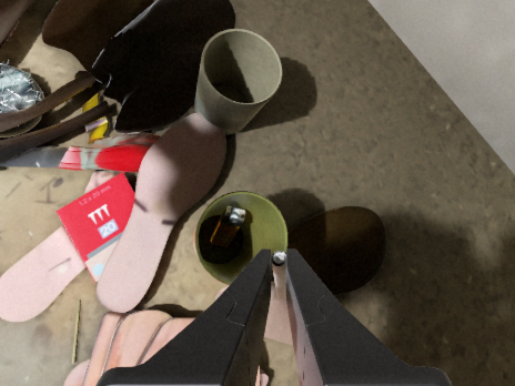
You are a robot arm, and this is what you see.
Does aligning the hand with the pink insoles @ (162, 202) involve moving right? No.
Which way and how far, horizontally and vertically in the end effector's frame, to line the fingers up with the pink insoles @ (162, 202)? Left 0.122m, then down 0.111m.
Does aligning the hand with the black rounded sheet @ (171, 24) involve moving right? No.
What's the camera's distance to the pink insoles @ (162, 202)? Around 0.376m.
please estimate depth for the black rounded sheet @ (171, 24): Around 0.398m.
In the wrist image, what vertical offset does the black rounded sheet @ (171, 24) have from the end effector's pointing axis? Up 0.041m.
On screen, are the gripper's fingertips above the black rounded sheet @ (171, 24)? No.
